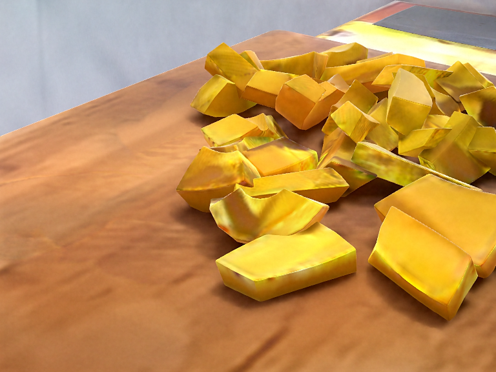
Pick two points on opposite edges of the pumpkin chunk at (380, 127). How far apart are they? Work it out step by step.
Real size ≈ 13.0 cm
Edge pixels: (202, 127), (494, 127)
Size in pixels = 494 - 202 = 292 px
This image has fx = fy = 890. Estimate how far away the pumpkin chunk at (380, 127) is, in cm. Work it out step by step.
Distance from the camera = focal length * real size / size in pixels = 890 * 13.0 / 292 = 39.6 cm
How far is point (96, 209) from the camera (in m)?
0.362
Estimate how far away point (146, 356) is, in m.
0.275
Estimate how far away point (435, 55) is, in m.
0.638
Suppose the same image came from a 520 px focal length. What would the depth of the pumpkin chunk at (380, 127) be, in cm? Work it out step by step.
Distance from the camera = focal length * real size / size in pixels = 520 * 13.0 / 292 = 23.2 cm
